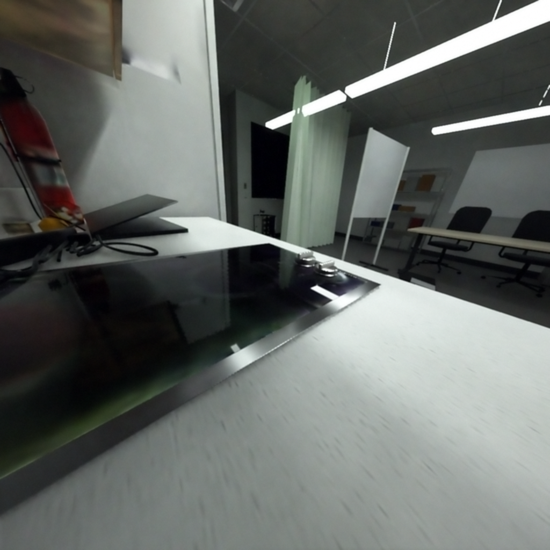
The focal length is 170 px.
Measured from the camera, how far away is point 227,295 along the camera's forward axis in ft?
0.721

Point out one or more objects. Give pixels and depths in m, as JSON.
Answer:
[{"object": "laptop", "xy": [124, 215], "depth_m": 0.484}, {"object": "hob knob", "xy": [325, 271], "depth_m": 0.293}]

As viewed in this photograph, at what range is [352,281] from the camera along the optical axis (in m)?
0.285

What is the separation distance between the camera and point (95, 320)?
164 millimetres

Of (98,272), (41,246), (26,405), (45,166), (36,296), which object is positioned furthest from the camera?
(45,166)

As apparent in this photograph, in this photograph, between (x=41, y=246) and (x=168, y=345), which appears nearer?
(x=168, y=345)

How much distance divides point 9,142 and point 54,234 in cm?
39.9

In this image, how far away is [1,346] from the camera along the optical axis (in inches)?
5.19

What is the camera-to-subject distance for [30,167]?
1.536 feet

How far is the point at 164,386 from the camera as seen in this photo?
0.112 meters

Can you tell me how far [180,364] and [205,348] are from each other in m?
0.020

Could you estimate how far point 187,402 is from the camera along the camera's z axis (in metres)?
0.105

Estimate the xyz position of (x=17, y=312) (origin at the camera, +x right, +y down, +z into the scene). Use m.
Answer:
(-0.253, 0.037, 0.167)

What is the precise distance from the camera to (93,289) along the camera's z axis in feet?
0.695

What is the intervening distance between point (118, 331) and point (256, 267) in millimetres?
206

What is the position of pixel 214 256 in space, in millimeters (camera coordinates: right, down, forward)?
(-128, -39, 356)

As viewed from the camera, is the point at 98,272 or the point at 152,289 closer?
the point at 152,289

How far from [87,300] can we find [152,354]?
0.435ft
